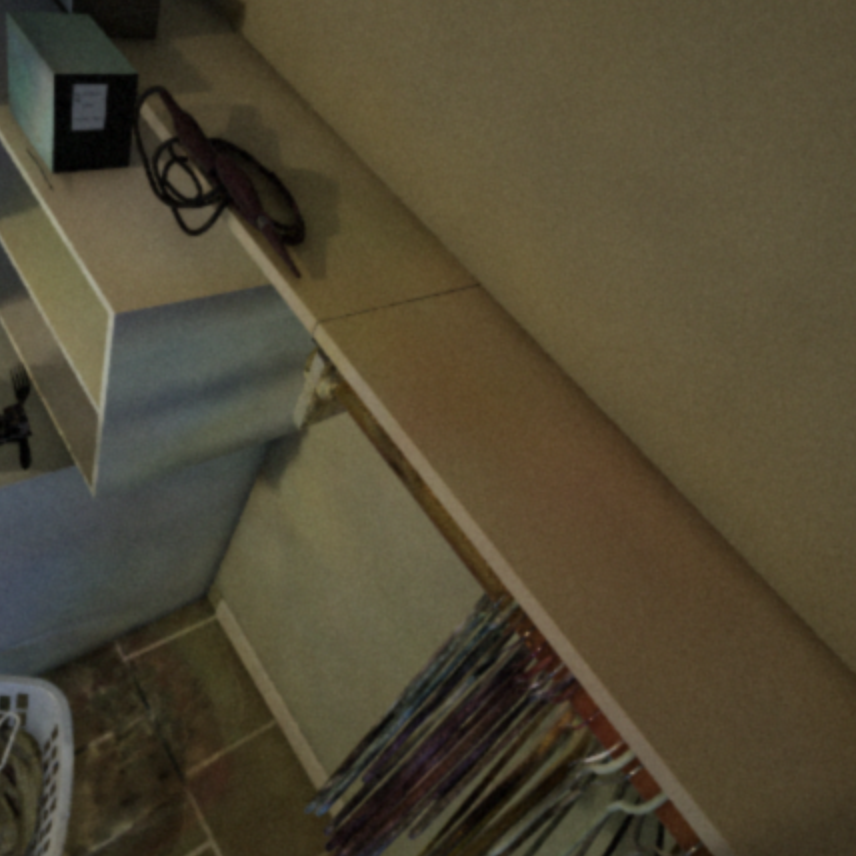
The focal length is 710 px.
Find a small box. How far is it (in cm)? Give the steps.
Position in the image: (51, 101)
Edge pixels: (70, 14), (75, 171)
Size in pixels = √((75 − 70)² + (171 − 14)²) = 157 px
Physical size ≈ 20.0 cm
Depth = focal length × physical size / size in pixels = 710 × 20.0 / 157 = 90.4 cm
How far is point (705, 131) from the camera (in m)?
0.640
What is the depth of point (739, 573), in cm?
70.2
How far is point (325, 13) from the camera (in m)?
0.973
